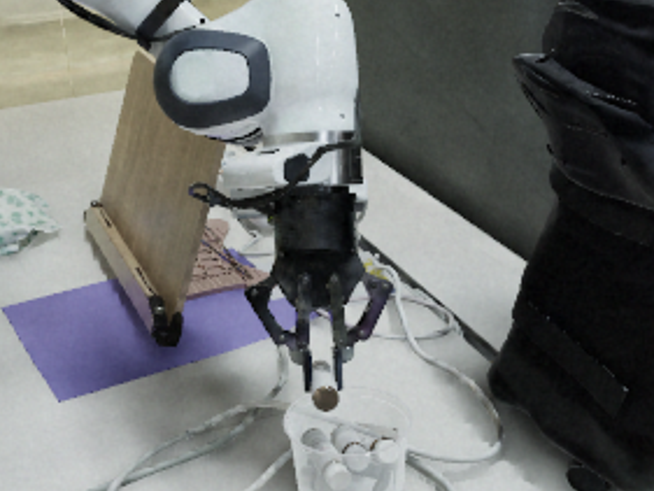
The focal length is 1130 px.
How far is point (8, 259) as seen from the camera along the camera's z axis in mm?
1552

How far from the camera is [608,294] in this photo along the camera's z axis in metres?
1.030

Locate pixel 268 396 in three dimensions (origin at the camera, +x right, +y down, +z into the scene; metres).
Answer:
(-0.060, 0.157, 1.160)

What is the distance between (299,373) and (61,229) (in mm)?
559

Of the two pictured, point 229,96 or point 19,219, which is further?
point 19,219

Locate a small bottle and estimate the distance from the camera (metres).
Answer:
[327,399], 0.979 metres

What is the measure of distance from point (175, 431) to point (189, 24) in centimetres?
40.9

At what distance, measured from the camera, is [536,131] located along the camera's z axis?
143.8cm

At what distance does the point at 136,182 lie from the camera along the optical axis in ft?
4.859

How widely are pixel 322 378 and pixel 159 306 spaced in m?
0.356

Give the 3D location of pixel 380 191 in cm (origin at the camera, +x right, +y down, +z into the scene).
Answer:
(8.1, -8.1, 171.8)

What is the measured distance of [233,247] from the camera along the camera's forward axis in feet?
5.105

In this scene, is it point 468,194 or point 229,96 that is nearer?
point 229,96

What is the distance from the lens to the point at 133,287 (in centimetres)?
136.8

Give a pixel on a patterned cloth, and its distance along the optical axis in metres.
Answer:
(5,210), 1.630 metres

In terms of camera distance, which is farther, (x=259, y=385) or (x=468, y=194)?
(x=468, y=194)

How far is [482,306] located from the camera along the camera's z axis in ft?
4.487

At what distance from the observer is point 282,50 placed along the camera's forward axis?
0.968 metres

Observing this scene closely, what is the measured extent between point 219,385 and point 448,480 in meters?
0.297
